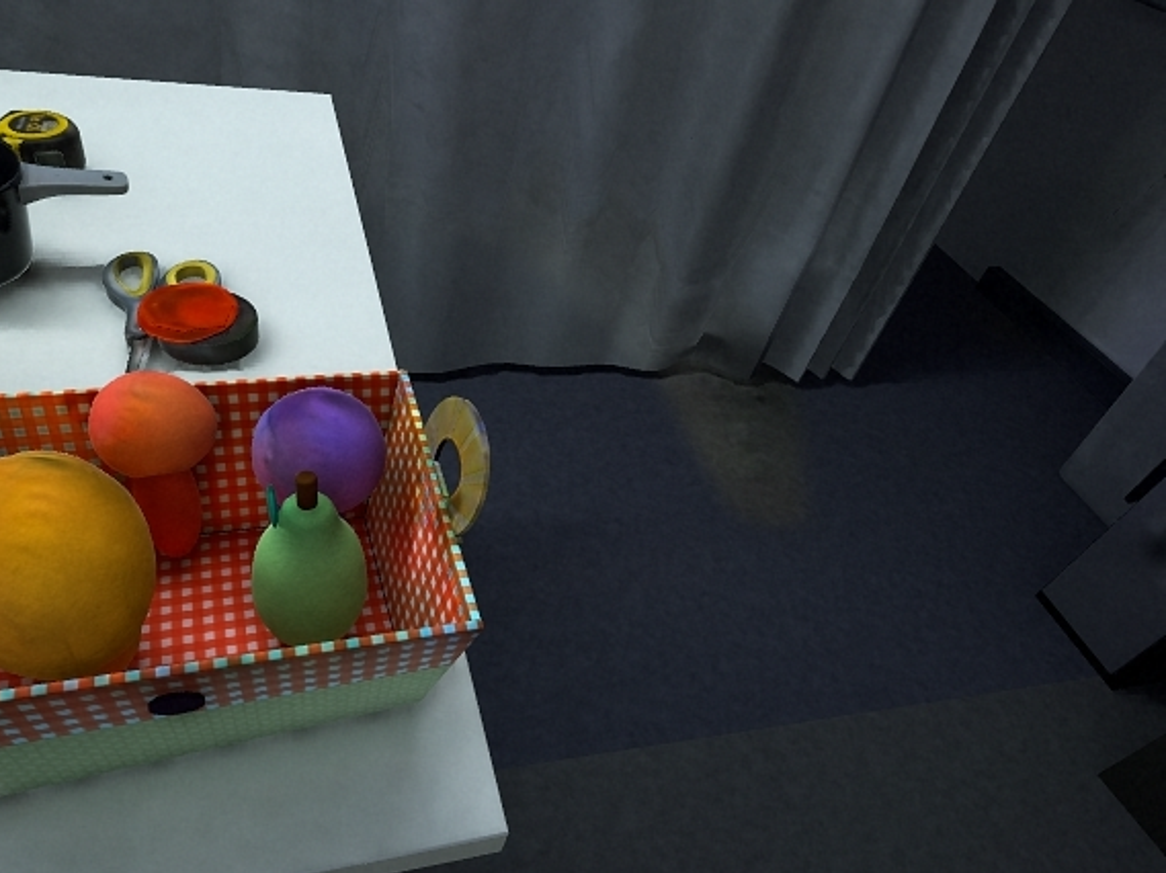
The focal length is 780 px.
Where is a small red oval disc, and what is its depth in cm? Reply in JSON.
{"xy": [183, 304], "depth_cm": 58.8}
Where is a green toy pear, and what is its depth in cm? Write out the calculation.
Position in the image: (320, 591)
Edge pixels: (254, 559), (364, 559)
Size in the image = 364 − 254 = 110 px
True size ≈ 5.3 cm
Distance from the camera = focal length × true size / size in the image = 780 × 5.3 / 110 = 37.6 cm
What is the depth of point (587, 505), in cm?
164.4
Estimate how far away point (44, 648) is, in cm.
30.1
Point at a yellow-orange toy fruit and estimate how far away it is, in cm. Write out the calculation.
Position in the image: (33, 609)
Edge pixels: (19, 676), (64, 453)
Size in the image = √((64 − 19)² + (676 − 453)²) = 227 px
True size ≈ 9.4 cm
Distance from the camera = focal length × true size / size in the image = 780 × 9.4 / 227 = 32.3 cm
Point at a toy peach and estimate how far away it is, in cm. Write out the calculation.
Position in the image: (173, 412)
Edge pixels: (120, 375), (200, 503)
Size in the image = √((200 − 120)² + (503 − 375)²) = 151 px
True size ≈ 7.9 cm
Distance from the camera = focal length × true size / size in the image = 780 × 7.9 / 151 = 40.8 cm
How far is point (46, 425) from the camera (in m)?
0.405
